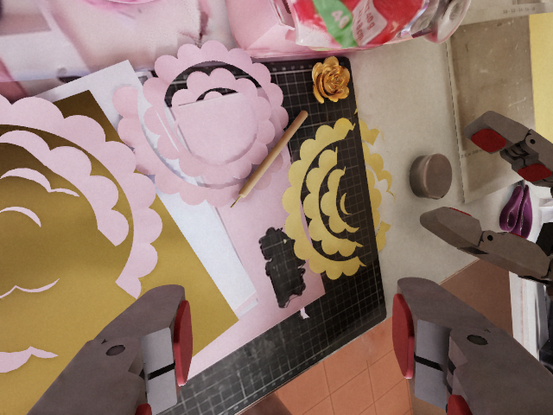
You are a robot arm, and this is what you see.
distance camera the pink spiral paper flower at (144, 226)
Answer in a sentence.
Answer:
The depth of the pink spiral paper flower at (144, 226) is 229 mm.
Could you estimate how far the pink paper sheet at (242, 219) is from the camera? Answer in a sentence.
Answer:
The pink paper sheet at (242, 219) lies at roughly 272 mm from the camera.
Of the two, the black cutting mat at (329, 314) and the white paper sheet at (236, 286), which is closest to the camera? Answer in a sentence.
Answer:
When the black cutting mat at (329, 314) and the white paper sheet at (236, 286) are compared by distance to the camera, the closer is the white paper sheet.
